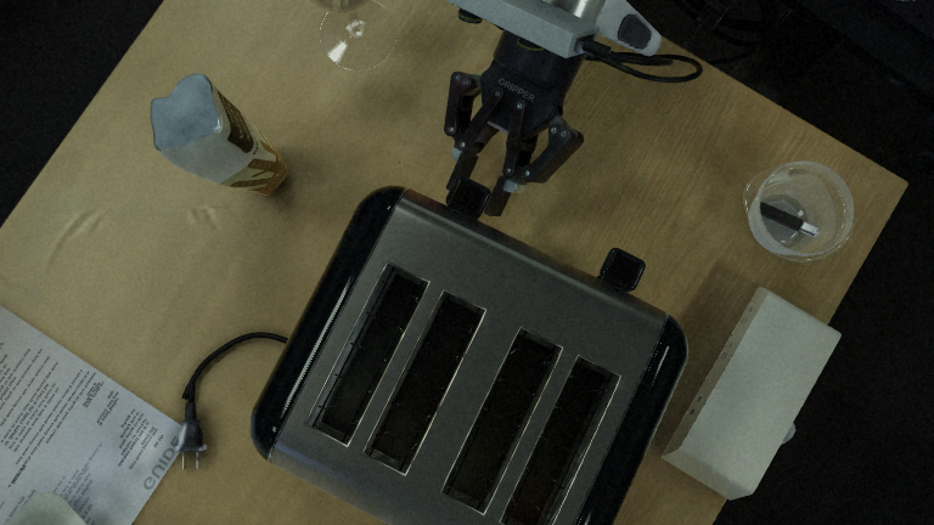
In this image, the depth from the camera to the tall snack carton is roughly 708 mm.
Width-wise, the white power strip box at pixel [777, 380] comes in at 87 mm.
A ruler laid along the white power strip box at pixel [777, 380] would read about 183 mm.
